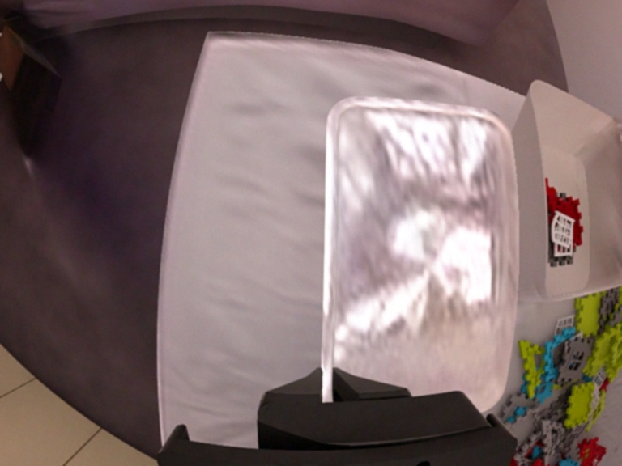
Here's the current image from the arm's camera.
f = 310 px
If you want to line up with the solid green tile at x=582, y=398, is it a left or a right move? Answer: right
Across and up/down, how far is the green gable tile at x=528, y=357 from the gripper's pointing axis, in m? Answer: right: 0.21, down: 0.05
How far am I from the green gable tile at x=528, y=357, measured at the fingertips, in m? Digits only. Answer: 0.23
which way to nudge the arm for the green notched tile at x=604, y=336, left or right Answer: right
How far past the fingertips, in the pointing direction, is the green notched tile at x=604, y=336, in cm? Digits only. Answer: 6
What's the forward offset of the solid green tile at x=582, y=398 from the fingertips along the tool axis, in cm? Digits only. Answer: 6
